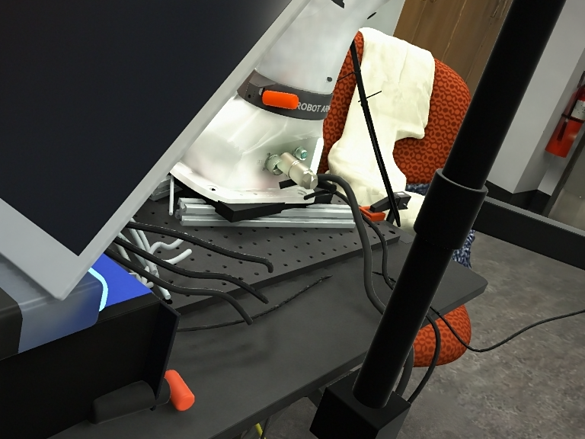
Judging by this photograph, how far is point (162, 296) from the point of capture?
22.76 inches

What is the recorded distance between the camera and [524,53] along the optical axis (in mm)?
412

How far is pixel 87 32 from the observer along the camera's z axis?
41.8 centimetres

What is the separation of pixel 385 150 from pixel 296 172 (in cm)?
74.5

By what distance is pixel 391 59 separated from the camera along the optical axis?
1.444 m

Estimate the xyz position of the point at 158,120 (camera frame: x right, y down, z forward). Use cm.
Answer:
(-8.1, -6.0, 36.9)

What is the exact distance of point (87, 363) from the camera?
0.395m

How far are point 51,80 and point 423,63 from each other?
1191 millimetres

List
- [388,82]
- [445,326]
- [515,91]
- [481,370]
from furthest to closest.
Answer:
[481,370] → [388,82] → [445,326] → [515,91]

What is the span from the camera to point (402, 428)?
1705 millimetres

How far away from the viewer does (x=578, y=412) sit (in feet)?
6.730

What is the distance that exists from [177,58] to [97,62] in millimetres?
58

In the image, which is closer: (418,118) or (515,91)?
(515,91)

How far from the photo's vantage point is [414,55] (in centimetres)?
146.1

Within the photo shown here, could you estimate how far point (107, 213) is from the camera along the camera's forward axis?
347 millimetres

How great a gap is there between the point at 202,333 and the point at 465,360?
5.768 ft

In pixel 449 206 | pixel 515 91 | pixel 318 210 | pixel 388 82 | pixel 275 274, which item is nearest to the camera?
pixel 515 91

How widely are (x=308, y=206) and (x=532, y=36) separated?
45.7cm

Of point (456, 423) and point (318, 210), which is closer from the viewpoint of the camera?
point (318, 210)

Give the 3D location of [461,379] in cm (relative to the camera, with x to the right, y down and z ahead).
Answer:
(56.0, 52.9, 201.8)

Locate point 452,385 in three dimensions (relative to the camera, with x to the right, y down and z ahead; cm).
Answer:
(51.8, 53.5, 197.4)

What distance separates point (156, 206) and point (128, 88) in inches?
14.64

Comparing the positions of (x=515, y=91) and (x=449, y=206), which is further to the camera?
(x=449, y=206)
